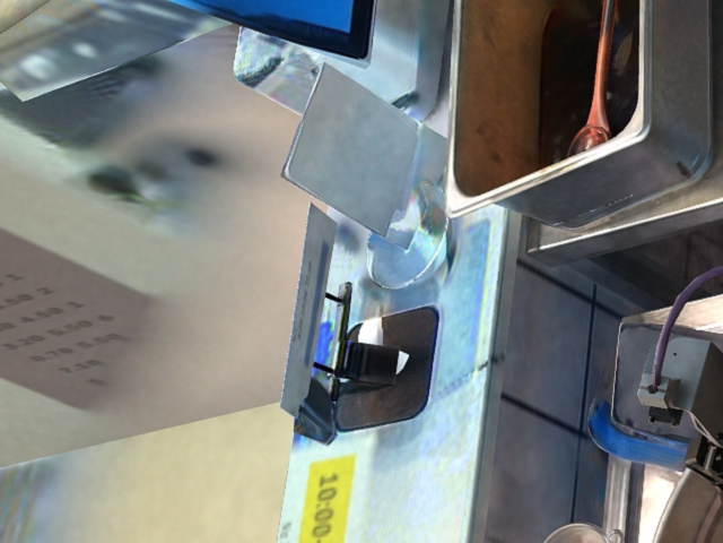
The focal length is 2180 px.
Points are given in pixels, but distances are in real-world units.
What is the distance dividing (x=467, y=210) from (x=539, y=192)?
0.240ft

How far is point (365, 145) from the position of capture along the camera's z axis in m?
2.307

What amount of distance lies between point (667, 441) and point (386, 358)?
31.9 cm

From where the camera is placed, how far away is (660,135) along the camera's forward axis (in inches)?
80.93

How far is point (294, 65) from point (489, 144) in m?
0.255

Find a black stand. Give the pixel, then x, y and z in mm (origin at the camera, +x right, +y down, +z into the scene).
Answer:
[362, 405], at (1, 143, 2332)

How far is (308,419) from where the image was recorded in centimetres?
221.8

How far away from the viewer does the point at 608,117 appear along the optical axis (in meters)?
2.190

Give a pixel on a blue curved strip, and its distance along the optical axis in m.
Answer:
(600, 412), 2.226 m

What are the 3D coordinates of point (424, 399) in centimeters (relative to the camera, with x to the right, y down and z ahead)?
(6.5, 13.3, 226.0)

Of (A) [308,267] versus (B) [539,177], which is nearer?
(B) [539,177]

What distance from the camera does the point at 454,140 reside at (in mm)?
2202

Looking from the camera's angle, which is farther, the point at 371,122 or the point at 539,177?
the point at 371,122

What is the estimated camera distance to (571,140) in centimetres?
224.2

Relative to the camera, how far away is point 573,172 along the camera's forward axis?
209.9 centimetres

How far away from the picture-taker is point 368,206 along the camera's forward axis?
2.324 m

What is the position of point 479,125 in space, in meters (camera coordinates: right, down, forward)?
(0.121, -0.150, 2.228)

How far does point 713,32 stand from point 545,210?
0.248m

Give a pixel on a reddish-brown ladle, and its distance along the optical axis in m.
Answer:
(585, 137), 2.217 m

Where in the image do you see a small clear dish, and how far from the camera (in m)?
(400, 270), 2.361 m
